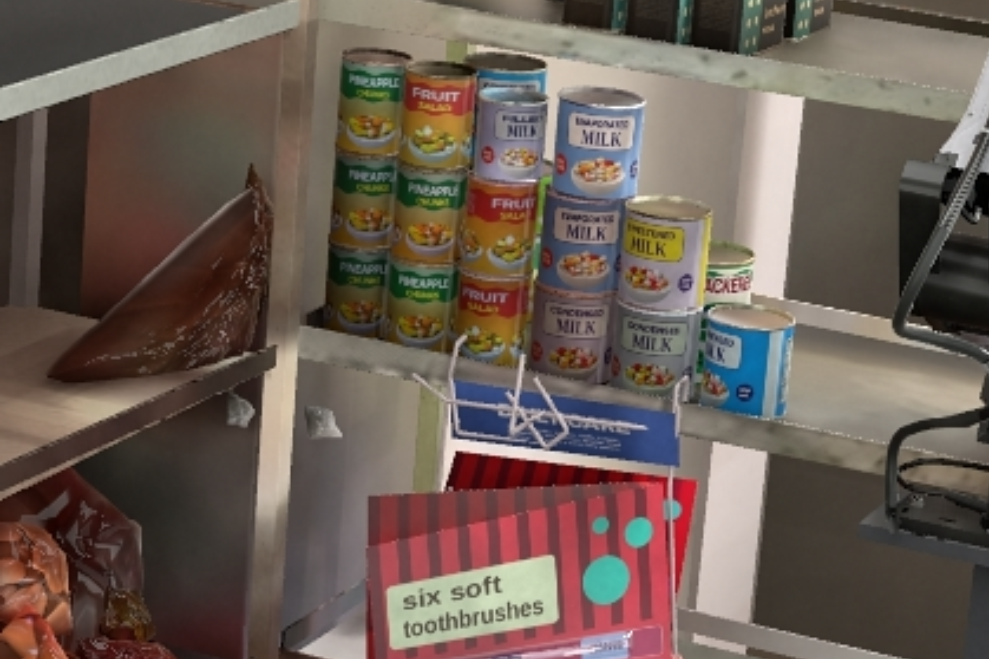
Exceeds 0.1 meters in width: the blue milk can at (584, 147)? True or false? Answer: False
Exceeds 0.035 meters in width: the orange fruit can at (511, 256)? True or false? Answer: True
